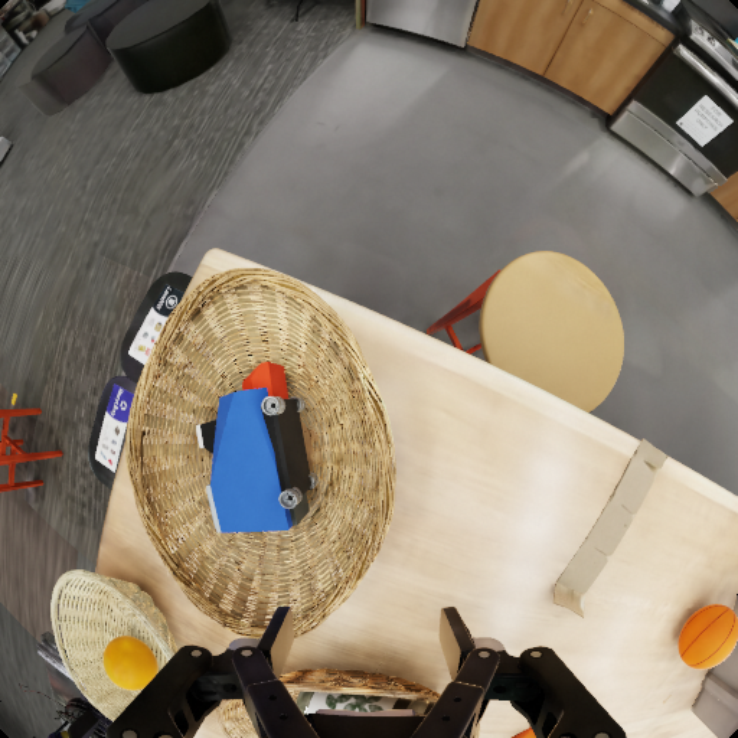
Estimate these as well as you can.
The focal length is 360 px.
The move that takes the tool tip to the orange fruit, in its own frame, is 220 mm to the left, 142 mm down and 53 mm forward.
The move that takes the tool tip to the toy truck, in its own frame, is 64 mm to the left, 88 mm up and 48 mm forward.
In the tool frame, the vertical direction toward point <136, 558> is down.
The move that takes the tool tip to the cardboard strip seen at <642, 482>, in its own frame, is 261 mm to the right, 26 mm up and 109 mm forward.
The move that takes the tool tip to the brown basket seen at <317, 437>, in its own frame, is 36 mm to the left, 83 mm up and 102 mm forward.
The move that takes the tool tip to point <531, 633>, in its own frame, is 153 mm to the right, 114 mm down and 111 mm forward.
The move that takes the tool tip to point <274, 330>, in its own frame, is 63 mm to the left, 156 mm up and 73 mm forward.
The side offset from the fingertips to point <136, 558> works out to 214 mm to the left.
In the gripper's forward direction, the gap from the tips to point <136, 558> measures 107 mm.
